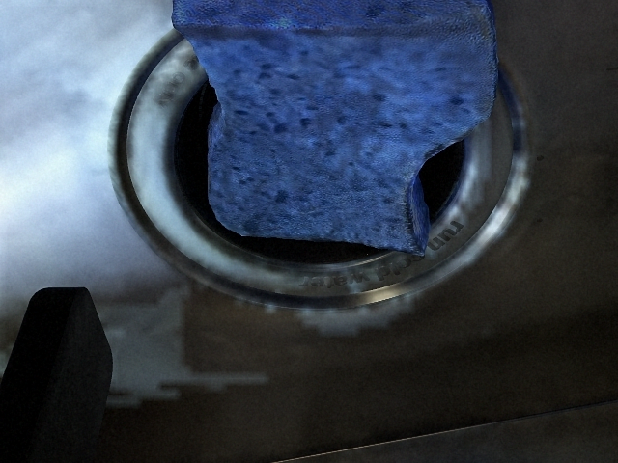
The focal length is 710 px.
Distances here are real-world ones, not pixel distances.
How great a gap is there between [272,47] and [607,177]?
4.71 inches

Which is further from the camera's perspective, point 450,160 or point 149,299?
point 149,299

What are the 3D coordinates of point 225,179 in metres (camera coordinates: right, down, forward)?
(-0.024, -0.015, 0.204)

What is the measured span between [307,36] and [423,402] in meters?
0.18

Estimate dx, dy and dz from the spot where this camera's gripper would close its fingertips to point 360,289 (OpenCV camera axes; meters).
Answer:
(0.008, 0.016, 0.139)

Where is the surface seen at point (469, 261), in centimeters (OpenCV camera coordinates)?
(5.4, 1.0, 24.1)

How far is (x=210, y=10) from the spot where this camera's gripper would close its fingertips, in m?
0.06

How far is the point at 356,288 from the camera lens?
0.839 ft

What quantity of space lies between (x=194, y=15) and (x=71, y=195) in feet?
0.31

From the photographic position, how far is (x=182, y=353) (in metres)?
0.27

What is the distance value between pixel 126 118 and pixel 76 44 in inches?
1.04

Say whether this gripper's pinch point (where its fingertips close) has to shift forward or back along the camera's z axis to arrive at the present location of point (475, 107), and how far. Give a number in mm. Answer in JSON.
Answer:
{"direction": "forward", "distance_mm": 52}

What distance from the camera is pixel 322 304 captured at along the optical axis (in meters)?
0.26

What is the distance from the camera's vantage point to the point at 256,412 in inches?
11.32

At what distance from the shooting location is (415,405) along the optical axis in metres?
0.28

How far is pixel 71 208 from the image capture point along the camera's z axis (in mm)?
222

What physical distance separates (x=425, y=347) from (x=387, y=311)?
2.2 centimetres

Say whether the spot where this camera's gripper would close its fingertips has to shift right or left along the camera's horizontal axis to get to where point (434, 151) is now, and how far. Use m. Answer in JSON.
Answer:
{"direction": "right", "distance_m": 0.022}

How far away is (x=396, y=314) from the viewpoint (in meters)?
0.26

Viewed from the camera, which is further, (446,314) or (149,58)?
(446,314)

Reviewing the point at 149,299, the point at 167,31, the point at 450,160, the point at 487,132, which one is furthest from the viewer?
the point at 149,299

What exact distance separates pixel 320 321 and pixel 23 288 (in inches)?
4.10

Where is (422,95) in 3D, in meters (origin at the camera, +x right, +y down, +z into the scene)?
(0.026, -0.031, 0.162)

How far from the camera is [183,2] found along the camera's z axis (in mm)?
145

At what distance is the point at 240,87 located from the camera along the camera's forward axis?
0.16 meters

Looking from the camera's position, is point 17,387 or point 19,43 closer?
point 17,387

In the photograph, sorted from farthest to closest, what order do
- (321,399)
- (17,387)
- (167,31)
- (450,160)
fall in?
(321,399) → (450,160) → (167,31) → (17,387)
